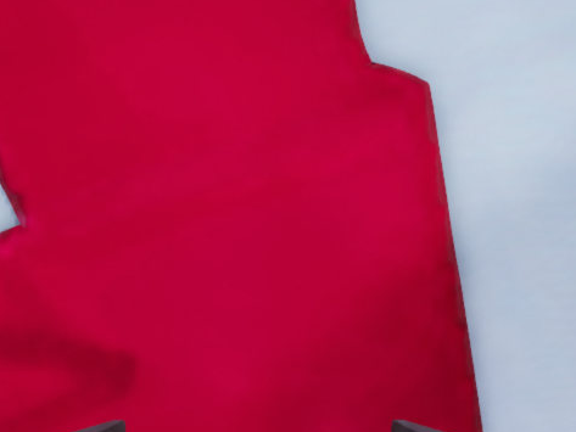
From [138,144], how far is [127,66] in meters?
0.023

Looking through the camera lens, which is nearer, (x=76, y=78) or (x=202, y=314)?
(x=76, y=78)

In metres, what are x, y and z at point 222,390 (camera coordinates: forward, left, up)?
(0.216, 0.022, -0.058)

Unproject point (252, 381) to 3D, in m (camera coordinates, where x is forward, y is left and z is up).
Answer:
(0.215, 0.012, -0.055)

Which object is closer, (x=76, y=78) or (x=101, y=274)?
(x=76, y=78)

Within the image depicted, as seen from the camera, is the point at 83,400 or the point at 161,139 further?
the point at 83,400

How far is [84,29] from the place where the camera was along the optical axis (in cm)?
17.1

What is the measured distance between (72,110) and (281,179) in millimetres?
65

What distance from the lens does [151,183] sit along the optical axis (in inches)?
7.38

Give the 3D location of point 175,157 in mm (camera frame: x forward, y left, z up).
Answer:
(186, 34, 18)

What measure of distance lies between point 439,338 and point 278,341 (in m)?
0.053

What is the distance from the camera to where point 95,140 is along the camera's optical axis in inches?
7.20

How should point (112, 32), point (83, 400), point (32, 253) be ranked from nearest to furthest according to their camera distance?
point (112, 32), point (32, 253), point (83, 400)

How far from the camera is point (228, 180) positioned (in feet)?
0.613

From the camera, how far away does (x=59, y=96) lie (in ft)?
0.583

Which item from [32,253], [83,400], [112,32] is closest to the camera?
[112,32]

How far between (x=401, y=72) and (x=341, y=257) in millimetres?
60

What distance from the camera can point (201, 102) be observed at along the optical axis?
18.0 cm

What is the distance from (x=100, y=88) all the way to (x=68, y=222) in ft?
0.141

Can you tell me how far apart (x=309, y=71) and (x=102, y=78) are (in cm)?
6.0

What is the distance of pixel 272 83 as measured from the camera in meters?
0.179

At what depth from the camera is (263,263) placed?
198mm

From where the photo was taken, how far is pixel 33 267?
7.65 inches
